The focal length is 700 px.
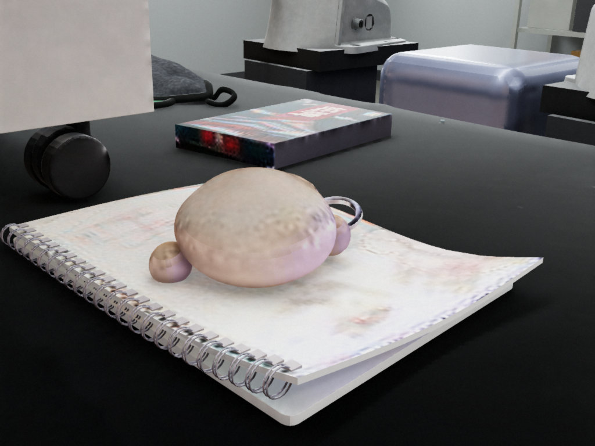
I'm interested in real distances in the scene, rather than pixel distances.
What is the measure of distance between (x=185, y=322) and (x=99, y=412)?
0.045 m

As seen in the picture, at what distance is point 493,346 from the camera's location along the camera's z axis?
0.871ft

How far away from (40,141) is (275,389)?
24.9cm

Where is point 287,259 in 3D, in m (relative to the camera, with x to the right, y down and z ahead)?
(-0.004, 0.014, 0.268)

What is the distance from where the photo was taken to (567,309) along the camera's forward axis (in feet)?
0.968

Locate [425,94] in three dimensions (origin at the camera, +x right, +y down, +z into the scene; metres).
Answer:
(0.157, -0.158, 0.857)

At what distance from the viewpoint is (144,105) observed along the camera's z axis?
1.347ft

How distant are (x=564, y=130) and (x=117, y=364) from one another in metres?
0.559

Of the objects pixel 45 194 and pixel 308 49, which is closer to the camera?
pixel 45 194

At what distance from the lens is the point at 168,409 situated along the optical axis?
22.5 cm

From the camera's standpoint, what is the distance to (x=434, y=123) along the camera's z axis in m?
0.638

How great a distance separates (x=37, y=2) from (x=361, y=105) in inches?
16.16

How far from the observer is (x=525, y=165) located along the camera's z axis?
0.507m

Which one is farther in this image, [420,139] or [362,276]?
[420,139]

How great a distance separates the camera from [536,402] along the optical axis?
232 mm

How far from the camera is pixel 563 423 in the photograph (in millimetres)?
222

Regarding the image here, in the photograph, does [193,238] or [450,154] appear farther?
[450,154]
